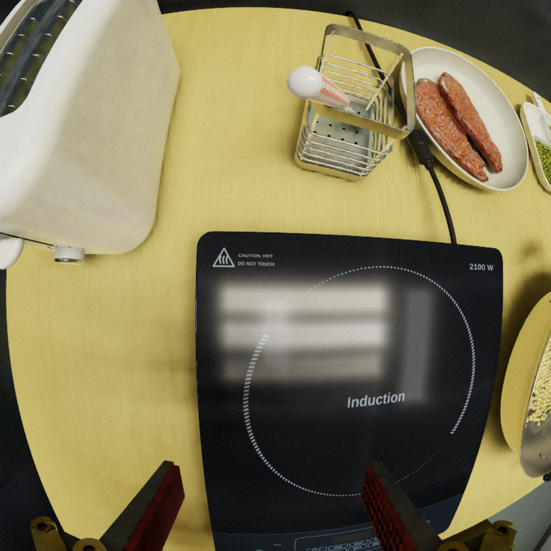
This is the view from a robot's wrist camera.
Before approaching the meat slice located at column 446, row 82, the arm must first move 0.212 m to the right and 0.338 m up.
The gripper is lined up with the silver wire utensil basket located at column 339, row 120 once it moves 0.043 m to the right and 0.199 m up.
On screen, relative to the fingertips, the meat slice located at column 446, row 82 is higher.
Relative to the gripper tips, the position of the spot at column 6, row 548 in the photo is lower.
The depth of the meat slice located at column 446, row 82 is 0.241 m.
